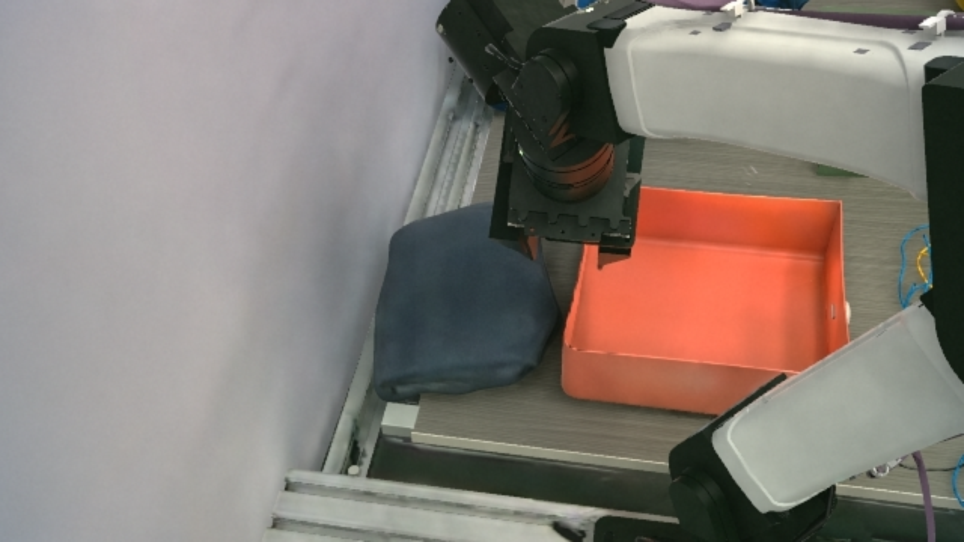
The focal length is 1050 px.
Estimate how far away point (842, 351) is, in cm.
47.6
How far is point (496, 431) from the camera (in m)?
0.764
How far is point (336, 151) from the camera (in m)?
0.777
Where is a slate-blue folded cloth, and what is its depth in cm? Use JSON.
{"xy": [454, 285], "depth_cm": 83.1}
